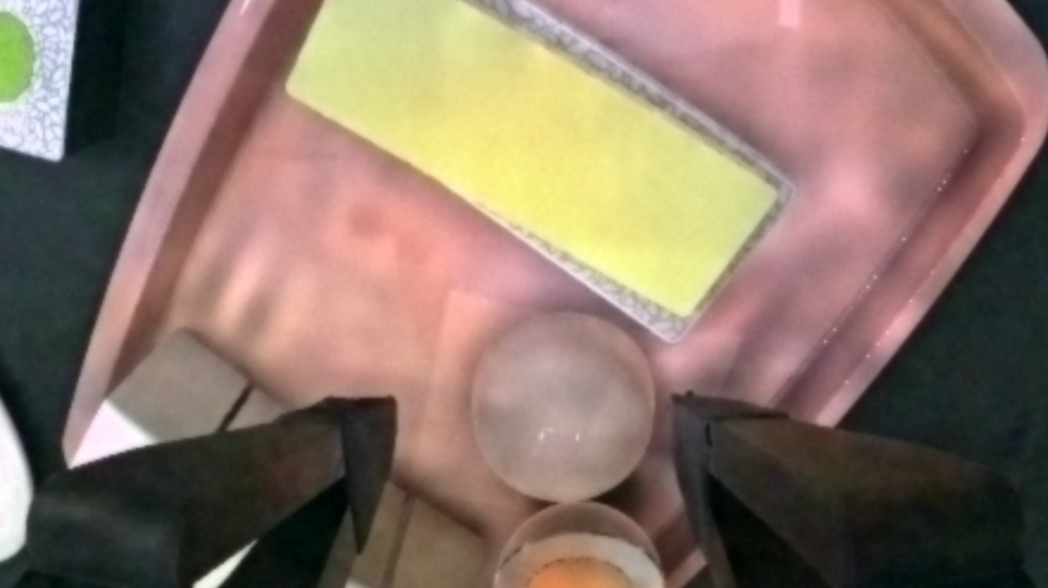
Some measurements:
Operator: From this photo, how wide is the white egg @ 565,408 in centimeters?
Robot: about 3.6 cm
Operator: Depth-wise, the yellow block @ 577,186 or the white egg @ 565,408: which comes first?
Robot: the yellow block
Operator: What's the yellow block @ 577,186's width in centimeters?
Robot: about 2.6 cm
